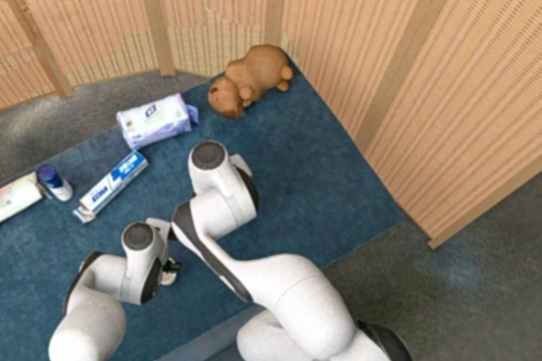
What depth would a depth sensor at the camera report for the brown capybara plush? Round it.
6 feet.
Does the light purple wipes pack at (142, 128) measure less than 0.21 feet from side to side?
No.
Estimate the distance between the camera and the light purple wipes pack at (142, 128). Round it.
6 feet.
